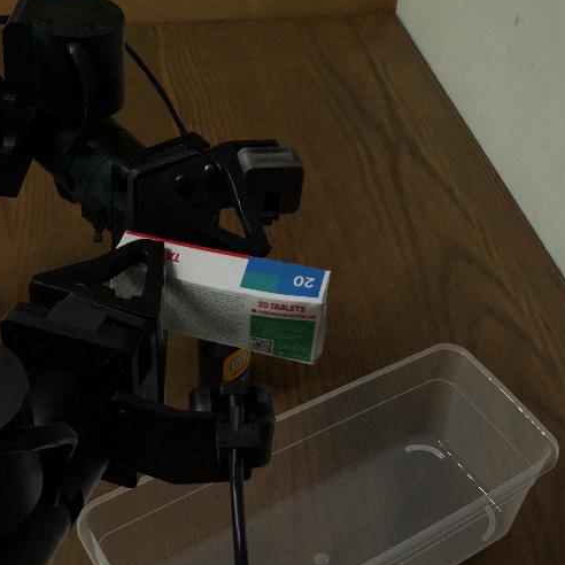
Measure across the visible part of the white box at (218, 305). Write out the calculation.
Actual size: about 5.3 cm
Opposite edges: (211, 340), (229, 251)
Apparent size = sqrt((229 - 211)^2 + (340 - 251)^2) = 91 px
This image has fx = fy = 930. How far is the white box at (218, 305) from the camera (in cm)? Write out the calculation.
Distance from the camera = focal length * actual size / apparent size = 930 * 5.3 / 91 = 54.2 cm
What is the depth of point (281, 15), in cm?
129.9
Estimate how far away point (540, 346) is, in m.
0.88
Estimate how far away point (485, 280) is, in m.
0.94
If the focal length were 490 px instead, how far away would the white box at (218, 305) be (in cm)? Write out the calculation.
Distance from the camera = focal length * actual size / apparent size = 490 * 5.3 / 91 = 28.5 cm
